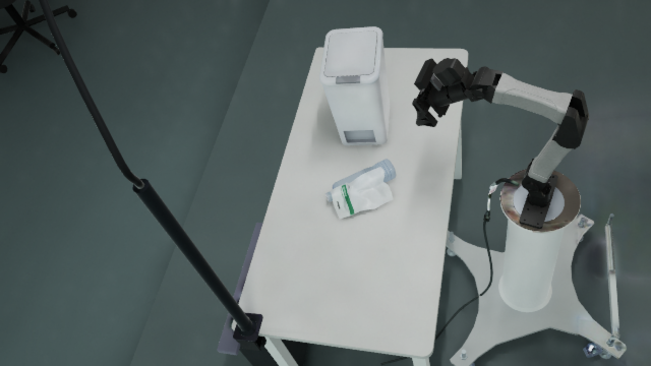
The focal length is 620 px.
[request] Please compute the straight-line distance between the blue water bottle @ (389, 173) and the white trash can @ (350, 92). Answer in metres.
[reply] approximately 0.30 metres
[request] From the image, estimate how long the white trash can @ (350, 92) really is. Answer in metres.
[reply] approximately 0.40 metres
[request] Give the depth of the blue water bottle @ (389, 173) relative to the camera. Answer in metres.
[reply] approximately 2.03 metres
